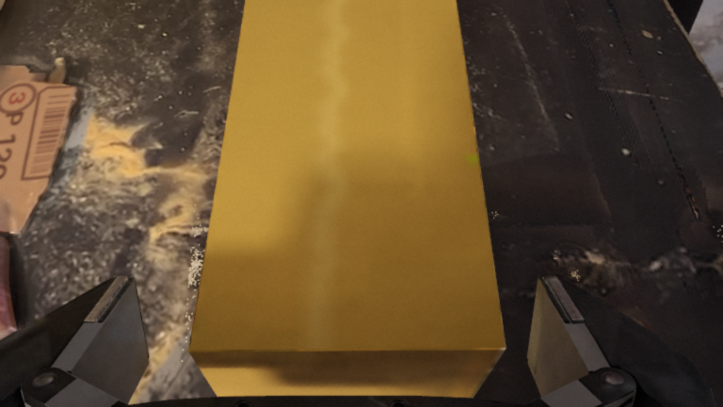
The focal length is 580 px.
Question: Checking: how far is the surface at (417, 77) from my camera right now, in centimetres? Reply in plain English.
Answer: Along the camera's viewing axis, the surface at (417, 77) is 20.3 centimetres out.

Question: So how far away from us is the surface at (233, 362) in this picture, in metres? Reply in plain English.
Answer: The surface at (233, 362) is at a depth of 0.157 metres.

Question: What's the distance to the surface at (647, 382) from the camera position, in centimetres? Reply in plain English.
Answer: The camera is separated from the surface at (647, 382) by 11.4 centimetres.

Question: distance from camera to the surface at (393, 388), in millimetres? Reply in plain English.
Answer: Looking through the camera, the surface at (393, 388) is about 179 millimetres away.

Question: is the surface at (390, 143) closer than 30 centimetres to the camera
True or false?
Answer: True.

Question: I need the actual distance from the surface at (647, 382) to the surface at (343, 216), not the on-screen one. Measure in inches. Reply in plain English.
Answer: The surface at (647, 382) and the surface at (343, 216) sit about 3.6 inches from each other.

